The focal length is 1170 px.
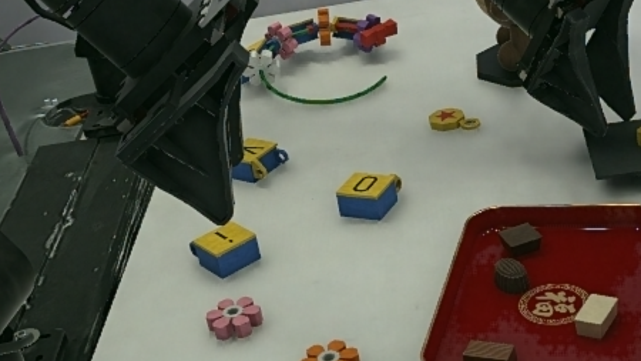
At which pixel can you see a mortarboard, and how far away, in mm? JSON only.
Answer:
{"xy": [628, 151], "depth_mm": 1062}

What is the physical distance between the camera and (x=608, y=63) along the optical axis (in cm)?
107.9

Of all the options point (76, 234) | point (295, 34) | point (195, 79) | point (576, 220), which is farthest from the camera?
point (295, 34)

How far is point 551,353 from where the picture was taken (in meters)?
0.849

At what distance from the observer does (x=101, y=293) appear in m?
1.053

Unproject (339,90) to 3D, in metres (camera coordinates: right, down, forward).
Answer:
(0.022, -0.105, 1.363)

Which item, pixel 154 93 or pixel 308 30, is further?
pixel 308 30

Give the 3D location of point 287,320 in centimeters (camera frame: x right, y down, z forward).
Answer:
(-2.8, 11.5, 95.6)

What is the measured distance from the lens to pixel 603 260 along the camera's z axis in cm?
94.4

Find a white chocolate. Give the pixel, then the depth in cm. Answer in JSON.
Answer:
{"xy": [600, 310], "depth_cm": 86.3}

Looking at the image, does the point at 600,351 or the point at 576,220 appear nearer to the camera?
the point at 600,351

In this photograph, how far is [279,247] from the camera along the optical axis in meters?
1.064

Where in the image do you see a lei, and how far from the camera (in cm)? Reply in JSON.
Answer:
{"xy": [271, 47], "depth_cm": 141.9}

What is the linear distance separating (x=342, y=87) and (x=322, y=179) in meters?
0.227

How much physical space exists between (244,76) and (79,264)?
40.1cm

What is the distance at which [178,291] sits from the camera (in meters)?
1.027

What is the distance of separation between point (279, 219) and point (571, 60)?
308 mm

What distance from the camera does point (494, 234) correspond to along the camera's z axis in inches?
39.75

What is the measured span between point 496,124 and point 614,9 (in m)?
0.201

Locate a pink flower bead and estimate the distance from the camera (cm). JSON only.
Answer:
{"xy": [227, 320], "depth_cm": 94.7}

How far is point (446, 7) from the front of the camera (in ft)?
5.071
